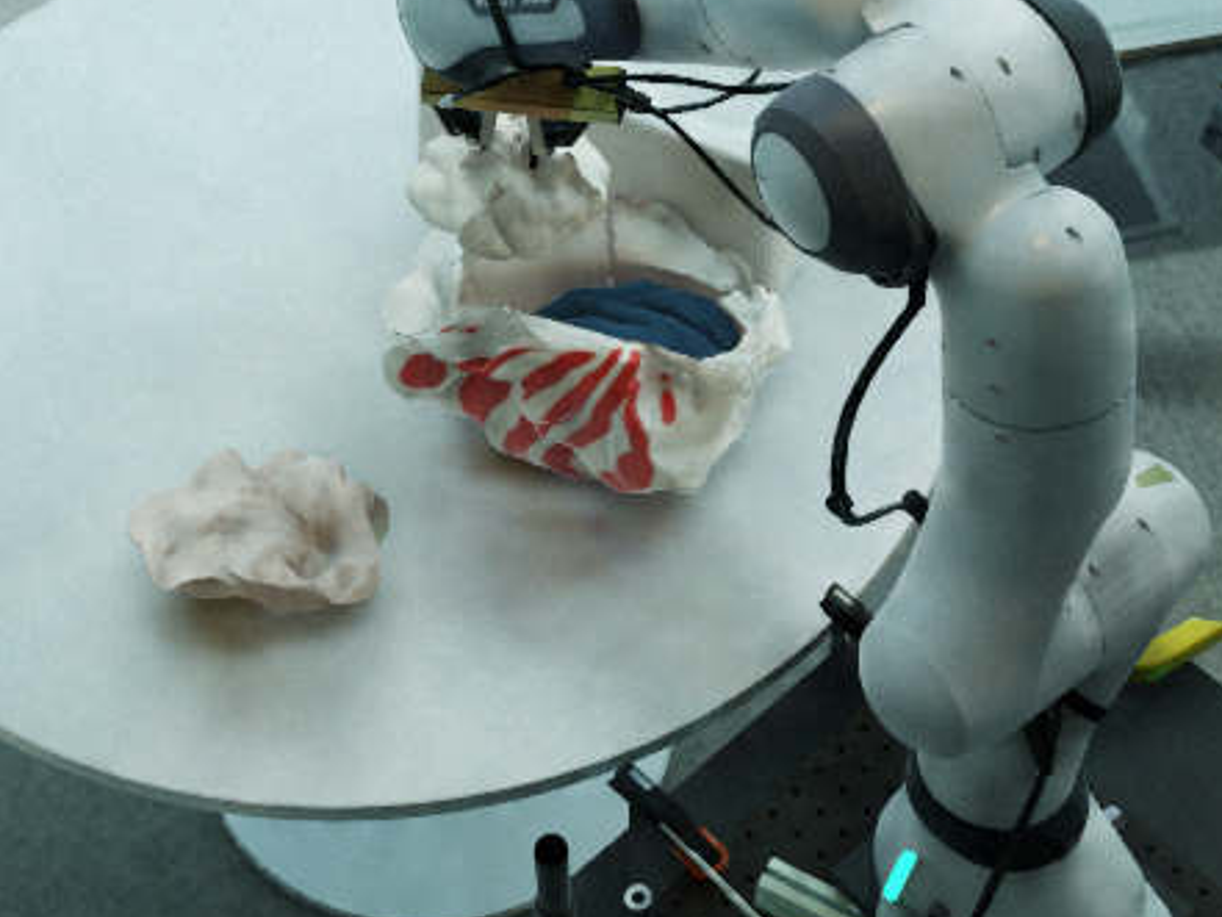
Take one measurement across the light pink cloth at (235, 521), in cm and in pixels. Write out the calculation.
Real size ≈ 18.8 cm
Opposite edges: (141, 502), (379, 550)
Size in the image = √((379 - 141)² + (550 - 502)²) = 243 px
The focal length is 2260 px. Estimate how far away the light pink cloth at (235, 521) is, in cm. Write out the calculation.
Distance from the camera = focal length · real size / size in the image = 2260 · 18.8 / 243 = 174.8 cm
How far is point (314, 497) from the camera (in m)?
1.778
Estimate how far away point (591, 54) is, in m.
1.353
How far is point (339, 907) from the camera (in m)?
2.382
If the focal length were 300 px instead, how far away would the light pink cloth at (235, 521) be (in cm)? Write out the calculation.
Distance from the camera = focal length · real size / size in the image = 300 · 18.8 / 243 = 23.2 cm
